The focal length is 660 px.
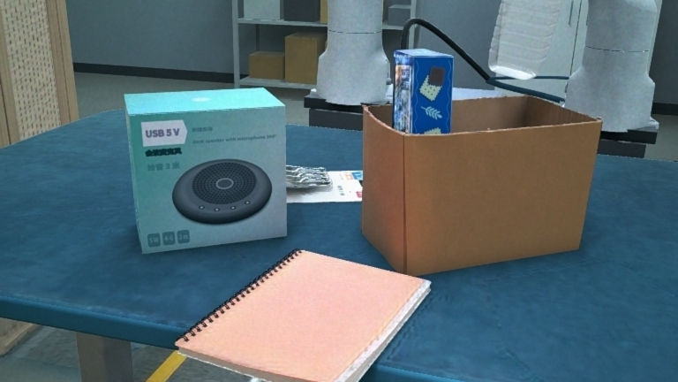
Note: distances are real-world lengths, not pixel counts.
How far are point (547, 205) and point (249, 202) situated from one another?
32.3 centimetres

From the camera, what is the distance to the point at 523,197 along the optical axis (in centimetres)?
69.4

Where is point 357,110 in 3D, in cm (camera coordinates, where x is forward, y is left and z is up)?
(134.1, -3.7, 16.3)

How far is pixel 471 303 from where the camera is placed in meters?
0.629

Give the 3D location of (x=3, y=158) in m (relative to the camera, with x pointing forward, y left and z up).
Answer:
(1.006, 0.509, 0.049)

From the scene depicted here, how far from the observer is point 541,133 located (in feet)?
2.209

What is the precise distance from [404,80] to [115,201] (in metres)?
0.416

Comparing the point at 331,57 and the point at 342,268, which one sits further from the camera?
the point at 331,57

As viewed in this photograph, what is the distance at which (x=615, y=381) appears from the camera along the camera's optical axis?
1.709ft

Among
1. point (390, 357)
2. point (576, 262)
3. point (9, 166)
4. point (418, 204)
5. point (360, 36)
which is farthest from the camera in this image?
point (360, 36)

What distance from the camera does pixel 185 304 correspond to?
0.615 metres

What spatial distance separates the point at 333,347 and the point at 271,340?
5.2 cm

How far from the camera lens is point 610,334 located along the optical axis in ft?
1.917

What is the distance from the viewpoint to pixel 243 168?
713 mm

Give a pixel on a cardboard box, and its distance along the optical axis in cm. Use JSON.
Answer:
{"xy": [492, 184], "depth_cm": 67.3}

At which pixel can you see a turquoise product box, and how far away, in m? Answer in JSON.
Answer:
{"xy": [194, 150], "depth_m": 0.688}

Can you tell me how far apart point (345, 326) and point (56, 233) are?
1.262 ft

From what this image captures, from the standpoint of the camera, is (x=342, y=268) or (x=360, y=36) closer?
(x=342, y=268)

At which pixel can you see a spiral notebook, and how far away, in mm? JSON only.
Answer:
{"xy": [296, 310], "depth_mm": 592}

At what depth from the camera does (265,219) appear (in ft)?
2.443
